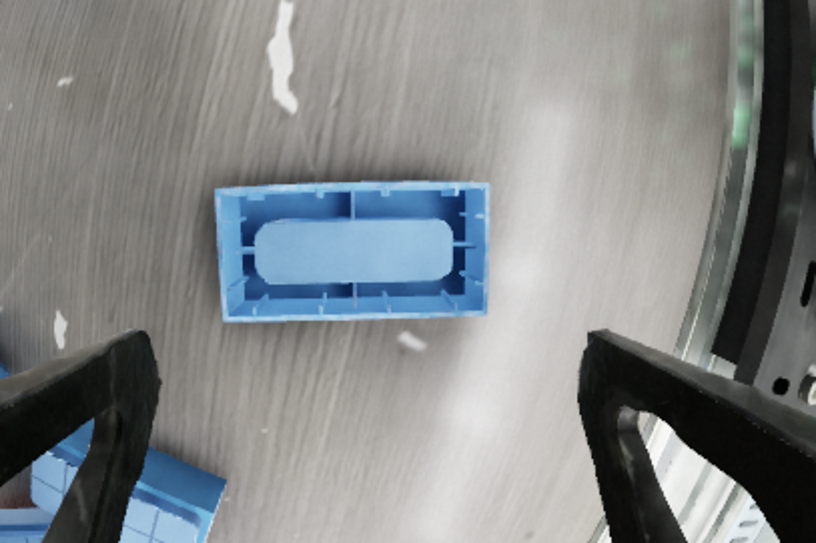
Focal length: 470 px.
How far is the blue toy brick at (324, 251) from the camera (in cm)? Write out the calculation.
Real size ≈ 6.5 cm
Edge pixels: (218, 253), (489, 248)
Size in pixels = sqrt((489 - 218)^2 + (253 - 248)^2) = 271 px
Depth = focal length * real size / size in pixels = 470 * 6.5 / 271 = 11.3 cm
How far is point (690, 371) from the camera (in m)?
0.060
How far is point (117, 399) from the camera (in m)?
0.074
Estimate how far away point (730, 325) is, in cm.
12.8
